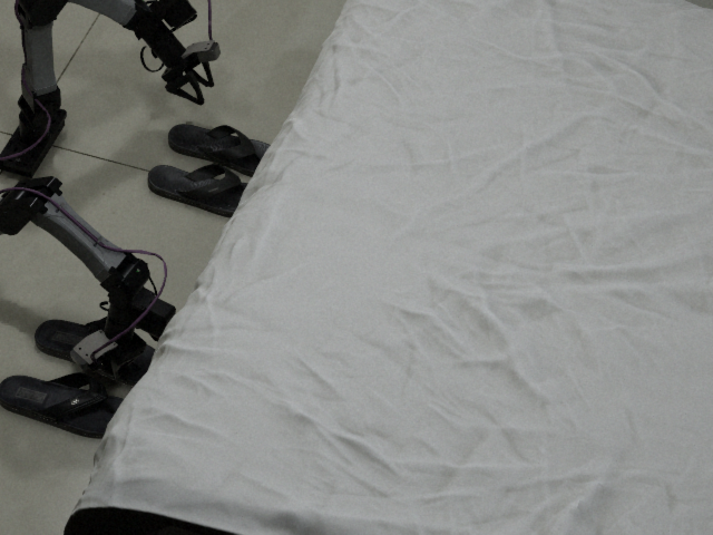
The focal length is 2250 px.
(1) Say the depth of the smooth black flip flop located at [69, 415]. (Unit: centimetres)
Solution: 437 cm.
(2) i need the depth for the textured black flip flop located at [202, 194]
(Unit: centimetres)
Solution: 477 cm.
(3) does the point at [491, 268] sit further than 200 cm away from the lens
(yes/no)
Solution: Yes.
(4) Estimate depth: the point at [306, 422]. (Unit: centimetres)
Solution: 376 cm.
(5) distance from the textured black flip flop located at [202, 194] to the smooth black flip flop located at [69, 415], in centimetres?
Solution: 64 cm.
(6) Relative to the camera, is the point at [670, 519] nearer than the point at [118, 302]? (yes/no)
Solution: Yes.
